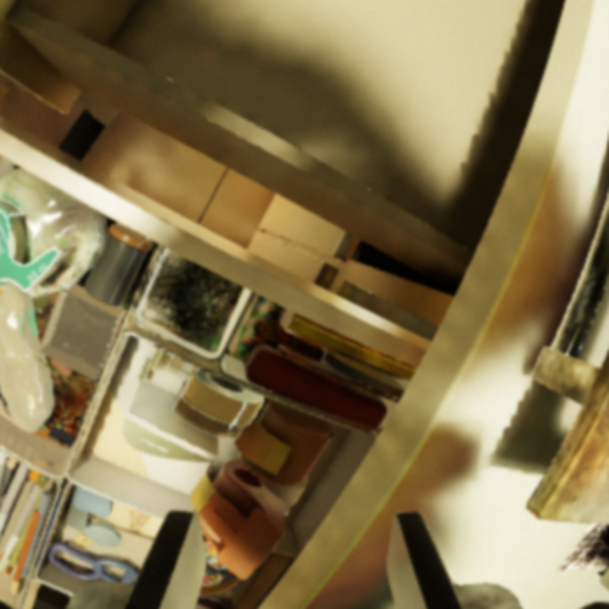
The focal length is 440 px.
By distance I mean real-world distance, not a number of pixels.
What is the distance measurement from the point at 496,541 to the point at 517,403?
0.100 m

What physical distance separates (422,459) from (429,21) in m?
0.411

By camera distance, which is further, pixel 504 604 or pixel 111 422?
pixel 111 422

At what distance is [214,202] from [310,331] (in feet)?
2.589

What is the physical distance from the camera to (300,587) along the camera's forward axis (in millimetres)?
213

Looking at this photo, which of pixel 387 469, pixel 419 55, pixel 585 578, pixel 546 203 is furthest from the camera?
pixel 419 55

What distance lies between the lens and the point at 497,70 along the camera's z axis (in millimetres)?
401

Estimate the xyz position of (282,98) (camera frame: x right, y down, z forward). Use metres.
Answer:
(-0.020, -0.183, 0.359)

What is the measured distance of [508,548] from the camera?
0.231m

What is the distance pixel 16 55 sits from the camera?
203mm

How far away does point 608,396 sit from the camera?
0.133 metres

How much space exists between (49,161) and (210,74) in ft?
0.676

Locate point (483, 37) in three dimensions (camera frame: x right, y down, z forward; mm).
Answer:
(203, -287, 389)

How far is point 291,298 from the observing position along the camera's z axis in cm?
23.4

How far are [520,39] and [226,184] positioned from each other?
30.53 inches

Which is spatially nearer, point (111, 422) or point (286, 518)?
point (111, 422)

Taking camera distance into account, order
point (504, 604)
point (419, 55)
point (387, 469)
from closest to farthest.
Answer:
point (504, 604) < point (387, 469) < point (419, 55)

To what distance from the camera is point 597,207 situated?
0.191m

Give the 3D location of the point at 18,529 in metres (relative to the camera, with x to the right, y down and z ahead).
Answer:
(-0.266, 0.228, 0.320)

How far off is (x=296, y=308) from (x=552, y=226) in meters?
0.139

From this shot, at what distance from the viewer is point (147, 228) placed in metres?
0.209

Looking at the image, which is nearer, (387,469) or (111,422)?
(387,469)

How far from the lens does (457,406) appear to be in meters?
0.192
